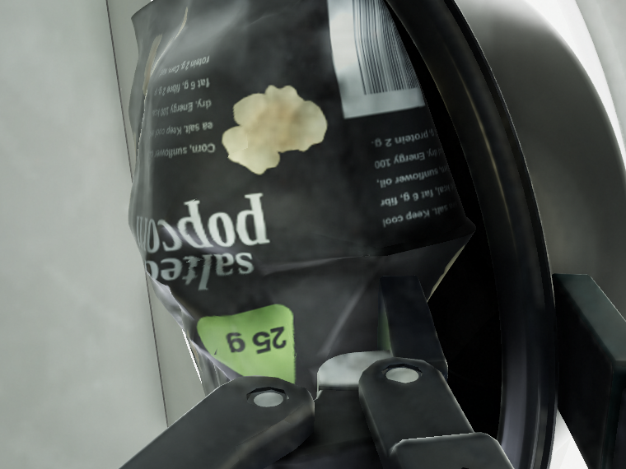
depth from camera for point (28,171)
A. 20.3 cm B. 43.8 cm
B.
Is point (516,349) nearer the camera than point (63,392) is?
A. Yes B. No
A.
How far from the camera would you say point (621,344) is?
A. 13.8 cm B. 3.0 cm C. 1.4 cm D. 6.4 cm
A.
